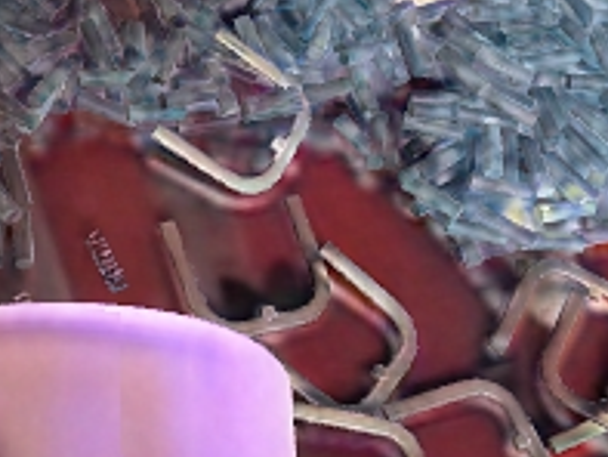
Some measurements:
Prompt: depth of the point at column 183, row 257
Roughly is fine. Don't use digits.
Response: Nineteen centimetres.

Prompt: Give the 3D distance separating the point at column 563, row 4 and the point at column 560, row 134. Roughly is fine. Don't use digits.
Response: Two centimetres.

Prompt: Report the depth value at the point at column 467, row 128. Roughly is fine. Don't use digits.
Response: Twenty-one centimetres.

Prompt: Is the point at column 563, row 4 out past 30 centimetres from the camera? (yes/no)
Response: No.

